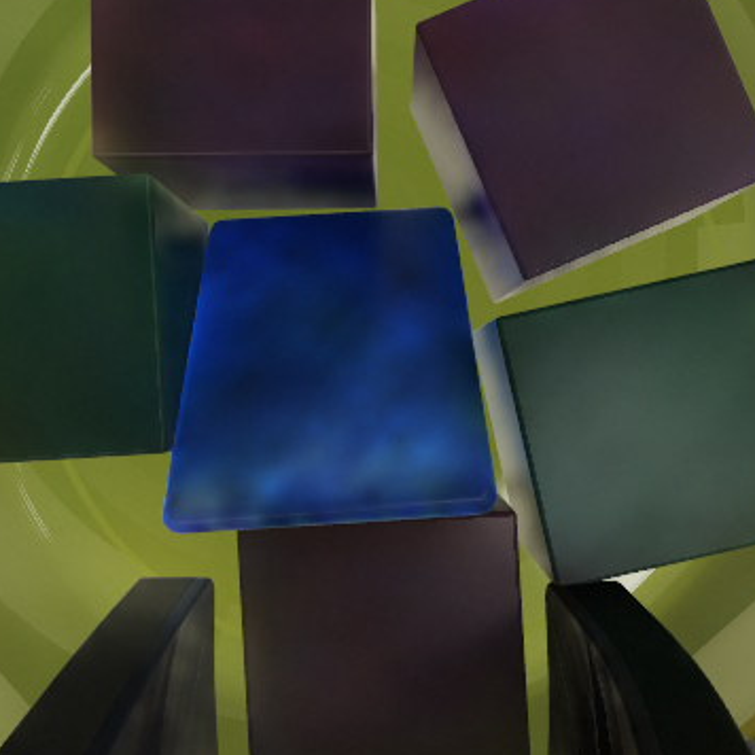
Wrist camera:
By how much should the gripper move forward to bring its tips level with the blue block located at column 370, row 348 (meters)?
Approx. 0.006 m.
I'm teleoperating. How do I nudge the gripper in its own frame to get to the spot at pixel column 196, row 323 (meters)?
0.019 m left, then 0.033 m up, then 0.010 m forward.
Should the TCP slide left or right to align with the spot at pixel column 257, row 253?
Left.
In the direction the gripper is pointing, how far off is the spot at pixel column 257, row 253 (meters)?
Approx. 0.018 m.
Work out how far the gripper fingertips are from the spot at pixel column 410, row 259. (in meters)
Approx. 0.043 m.
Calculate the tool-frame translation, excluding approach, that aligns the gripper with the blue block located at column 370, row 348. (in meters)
0.001 m left, then 0.031 m up.
